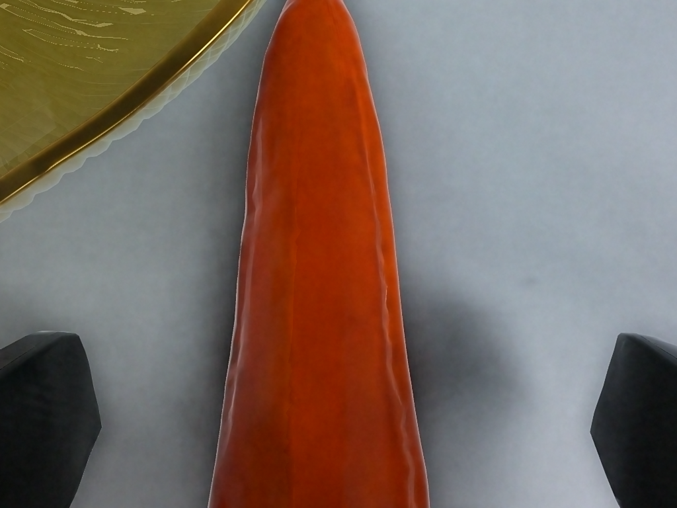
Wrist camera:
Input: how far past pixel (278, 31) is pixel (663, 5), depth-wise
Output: 0.9 in.
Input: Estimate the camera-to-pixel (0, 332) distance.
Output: 4.3 in from the camera.
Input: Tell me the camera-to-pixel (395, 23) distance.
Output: Pixel (395, 23) sits about 4.8 in away.
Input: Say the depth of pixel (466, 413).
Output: About 4.1 in.
